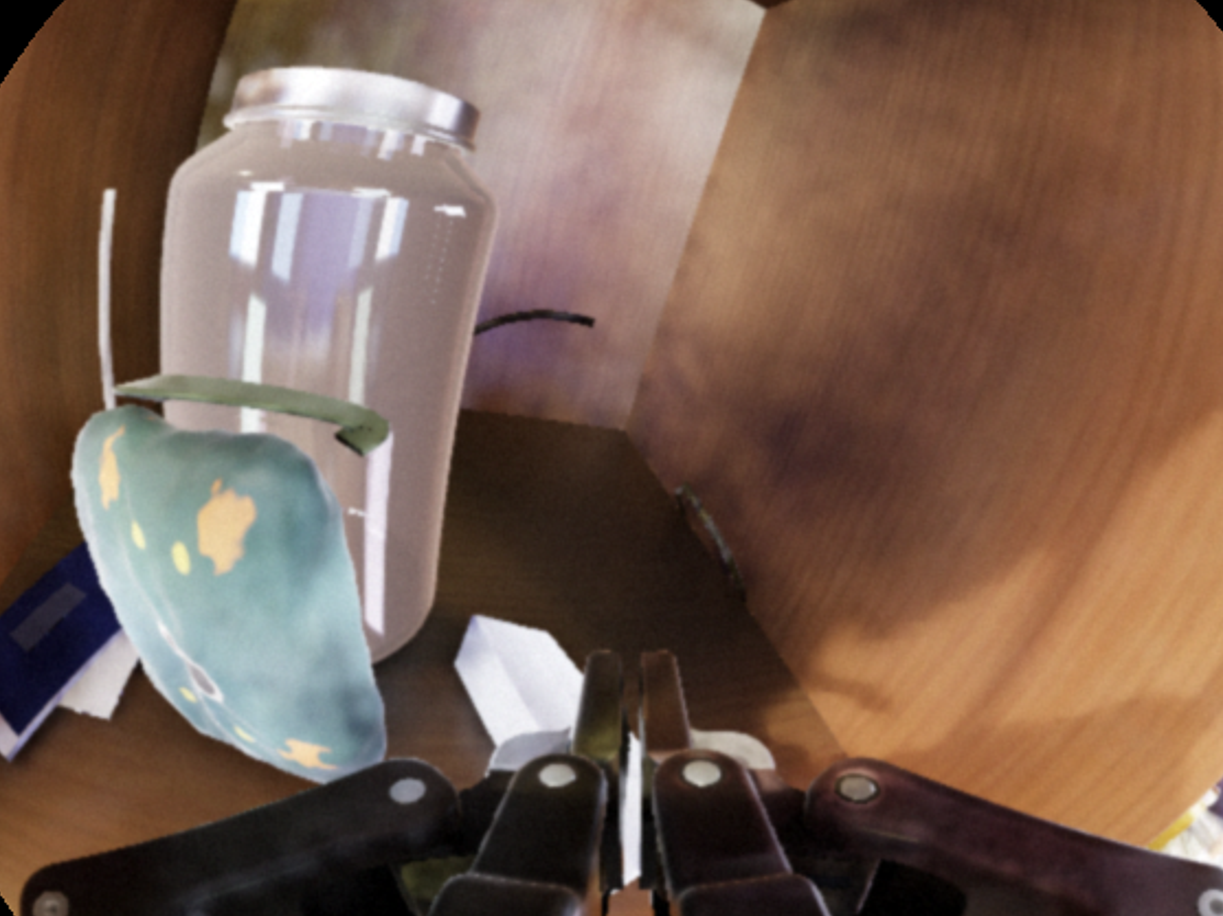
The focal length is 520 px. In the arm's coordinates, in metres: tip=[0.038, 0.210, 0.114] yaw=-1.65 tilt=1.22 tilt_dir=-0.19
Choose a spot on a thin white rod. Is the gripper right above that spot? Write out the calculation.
Thin white rod: at (102, 258)
Where the gripper would land: (587, 778)
Error right in the image ≈ -0.225 m
Error up in the image ≈ 0.065 m
Image right, in the arm's axes = (cos(yaw), sin(yaw)) = (cos(-1.65), sin(-1.65)) = (-0.079, -0.997)
Image up, in the arm's axes = (-sin(yaw), cos(yaw)) = (0.997, -0.079)
Move = error right * image right + error up * image up = -0.225 * (-0.079, -0.997) + 0.065 * (0.997, -0.079) = (0.083, 0.219) m
Target = tip + move = (0.038, 0.210) + (0.083, 0.219) = (0.121, 0.429) m
Distance to move = sqrt(0.083^2 + 0.219^2) = 0.234 m
Lined up (within 0.02 m)? 0.234 >= 0.02, so no
